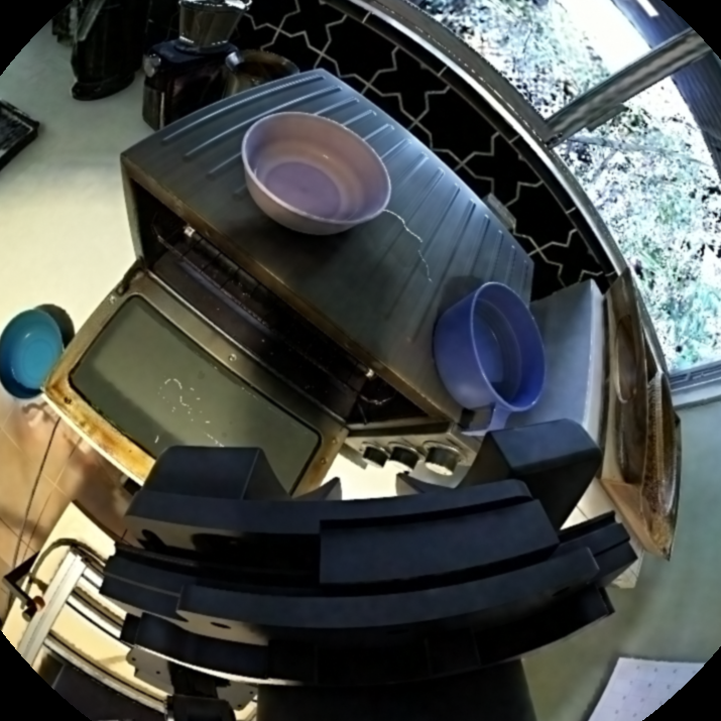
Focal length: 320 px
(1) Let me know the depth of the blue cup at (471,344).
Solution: ~8.2 inches.
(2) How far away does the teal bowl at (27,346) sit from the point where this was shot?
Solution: ~10.2 inches.
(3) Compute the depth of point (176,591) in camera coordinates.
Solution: ~1.2 inches.
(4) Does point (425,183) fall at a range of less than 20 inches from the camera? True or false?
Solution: True.
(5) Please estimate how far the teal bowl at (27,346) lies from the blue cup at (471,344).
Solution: ~21.0 inches.
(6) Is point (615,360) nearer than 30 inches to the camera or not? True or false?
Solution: True.
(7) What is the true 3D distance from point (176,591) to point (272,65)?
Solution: ~26.0 inches.
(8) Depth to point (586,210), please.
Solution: ~17.4 inches.
